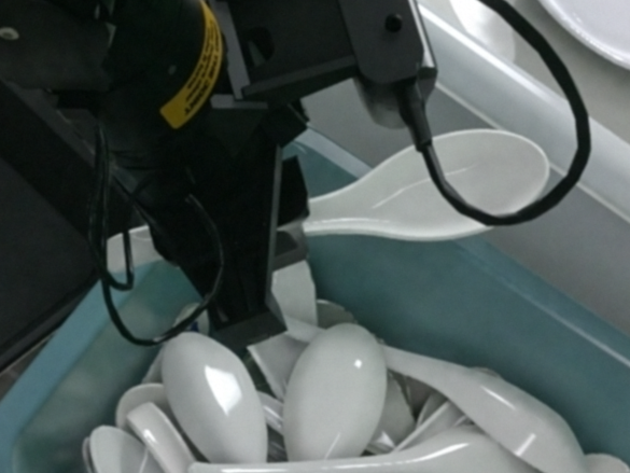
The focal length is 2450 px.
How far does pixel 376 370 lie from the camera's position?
978mm

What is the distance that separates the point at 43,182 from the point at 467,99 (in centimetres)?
19.6

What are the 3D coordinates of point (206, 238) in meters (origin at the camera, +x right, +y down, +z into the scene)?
(-0.036, 0.001, 0.805)

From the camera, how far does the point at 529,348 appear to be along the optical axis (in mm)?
998

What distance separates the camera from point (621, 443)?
1.004 metres

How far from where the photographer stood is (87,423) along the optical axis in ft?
3.136

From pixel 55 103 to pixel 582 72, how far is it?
0.438 metres

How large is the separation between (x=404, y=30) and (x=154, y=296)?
230 mm

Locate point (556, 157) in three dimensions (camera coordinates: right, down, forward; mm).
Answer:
(95, -31, 966)

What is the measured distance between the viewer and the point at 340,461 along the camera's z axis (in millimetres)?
950

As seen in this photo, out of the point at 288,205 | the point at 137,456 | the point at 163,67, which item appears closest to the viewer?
the point at 163,67

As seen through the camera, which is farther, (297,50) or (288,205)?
(288,205)

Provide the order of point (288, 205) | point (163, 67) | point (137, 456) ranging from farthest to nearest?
1. point (137, 456)
2. point (288, 205)
3. point (163, 67)

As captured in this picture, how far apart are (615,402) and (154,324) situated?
0.189 metres

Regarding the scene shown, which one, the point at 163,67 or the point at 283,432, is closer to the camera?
the point at 163,67

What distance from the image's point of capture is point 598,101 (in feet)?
3.690

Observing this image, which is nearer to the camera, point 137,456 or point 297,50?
point 297,50

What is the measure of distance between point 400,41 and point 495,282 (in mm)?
238

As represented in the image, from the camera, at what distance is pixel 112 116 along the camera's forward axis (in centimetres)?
74.1

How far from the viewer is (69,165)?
1.046m

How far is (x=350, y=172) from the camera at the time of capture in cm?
99.3

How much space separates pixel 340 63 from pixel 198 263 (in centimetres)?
8.4

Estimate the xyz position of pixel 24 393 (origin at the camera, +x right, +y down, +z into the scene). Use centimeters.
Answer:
(-10.7, 5.8, 89.7)
